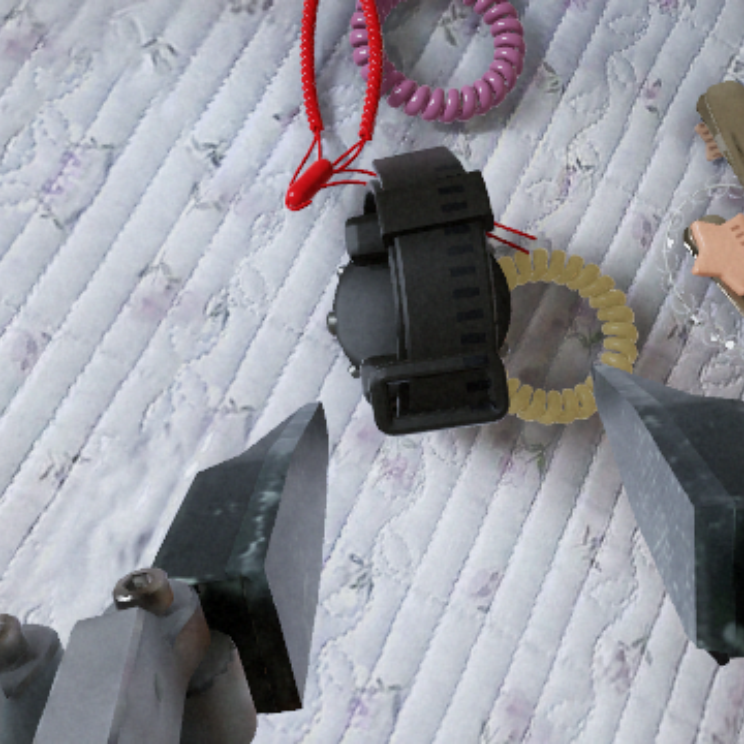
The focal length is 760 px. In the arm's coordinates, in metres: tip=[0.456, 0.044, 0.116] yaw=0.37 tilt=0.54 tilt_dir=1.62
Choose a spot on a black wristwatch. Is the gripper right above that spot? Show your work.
Black wristwatch: pixel (420, 292)
Where the gripper would land: (433, 414)
Gap right in the image ≈ -0.001 m
Gap up in the image ≈ 0.026 m
Image right, in the arm's axes = (cos(yaw), sin(yaw)) = (cos(0.37), sin(0.37)) = (0.932, 0.362)
Image up, in the arm's axes = (-sin(yaw), cos(yaw)) = (-0.362, 0.932)
Move = gap right × image right + gap up × image up = -0.001 × (0.932, 0.362) + 0.026 × (-0.362, 0.932) = (-0.010, 0.024) m
Goal = tip + move = (0.456, 0.044) + (-0.010, 0.024) = (0.446, 0.068) m
Distance to move = √((-0.010)² + 0.024²) = 0.026 m
Lined up (within 0.02 m)? 0.026 ≥ 0.02, so no
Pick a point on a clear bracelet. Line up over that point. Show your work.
Clear bracelet: pixel (666, 244)
Where the gripper would land: (433, 414)
Gap right in the image ≈ 0.088 m
Gap up in the image ≈ 0.049 m
Image right, in the arm's axes = (cos(yaw), sin(yaw)) = (cos(0.37), sin(0.37)) = (0.932, 0.362)
Image up, in the arm's axes = (-sin(yaw), cos(yaw)) = (-0.362, 0.932)
Move = gap right × image right + gap up × image up = 0.088 × (0.932, 0.362) + 0.049 × (-0.362, 0.932) = (0.064, 0.078) m
Goal = tip + move = (0.456, 0.044) + (0.064, 0.078) = (0.520, 0.122) m
Distance to move = √(0.064² + 0.078²) = 0.101 m
Lined up to begin with (within 0.02 m)? 0.101 ≥ 0.02, so no
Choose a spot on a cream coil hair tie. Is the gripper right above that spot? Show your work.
Cream coil hair tie: pixel (608, 304)
Where the gripper would land: (433, 414)
Gap right in the image ≈ 0.064 m
Gap up in the image ≈ 0.031 m
Image right, in the arm's axes = (cos(yaw), sin(yaw)) = (cos(0.37), sin(0.37)) = (0.932, 0.362)
Image up, in the arm's axes = (-sin(yaw), cos(yaw)) = (-0.362, 0.932)
Move = gap right × image right + gap up × image up = 0.064 × (0.932, 0.362) + 0.031 × (-0.362, 0.932) = (0.048, 0.052) m
Goal = tip + move = (0.456, 0.044) + (0.048, 0.052) = (0.504, 0.096) m
Distance to move = √(0.048² + 0.052²) = 0.071 m
Lined up (within 0.02 m)? 0.071 ≥ 0.02, so no
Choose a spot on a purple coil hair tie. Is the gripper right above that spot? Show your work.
Purple coil hair tie: pixel (418, 100)
Where the gripper would land: (433, 414)
Gap right in the image ≈ 0.015 m
Gap up in the image ≈ 0.098 m
Image right, in the arm's axes = (cos(yaw), sin(yaw)) = (cos(0.37), sin(0.37)) = (0.932, 0.362)
Image up, in the arm's axes = (-sin(yaw), cos(yaw)) = (-0.362, 0.932)
Move = gap right × image right + gap up × image up = 0.015 × (0.932, 0.362) + 0.098 × (-0.362, 0.932) = (-0.021, 0.097) m
Goal = tip + move = (0.456, 0.044) + (-0.021, 0.097) = (0.435, 0.141) m
Distance to move = √((-0.021)² + 0.097²) = 0.099 m
Lined up (within 0.02 m)? 0.099 ≥ 0.02, so no
